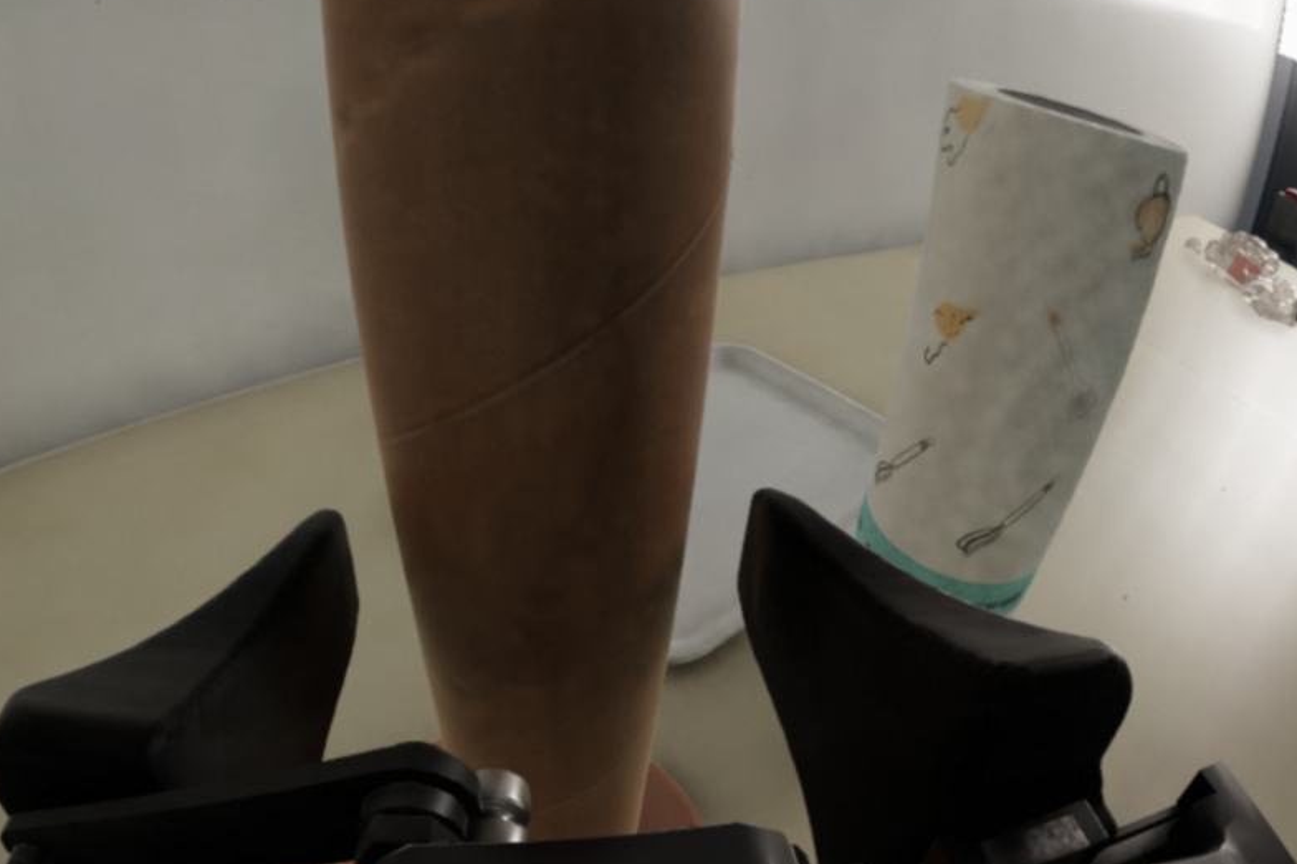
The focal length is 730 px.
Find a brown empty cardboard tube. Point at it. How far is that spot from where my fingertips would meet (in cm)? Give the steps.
Where the fingertips would meet: pixel (540, 554), depth ≈ 12.4 cm
Brown empty cardboard tube: pixel (521, 83), depth ≈ 5.9 cm
Ahead = object depth − fingertip depth = 5.9 − 12.4 = -6.5 cm
Right of the fingertips ≈ 0.1 cm
Down from the fingertips ≈ -4.8 cm
Straight-line distance = √(ahead² + right² + down²) = √((-6.5)² + 0.1² + (-4.8)²) = 8.1 cm
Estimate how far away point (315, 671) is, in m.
0.101
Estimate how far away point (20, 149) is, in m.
0.324
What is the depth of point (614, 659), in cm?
11.3
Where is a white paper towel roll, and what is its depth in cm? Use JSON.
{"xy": [993, 409], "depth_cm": 20.1}
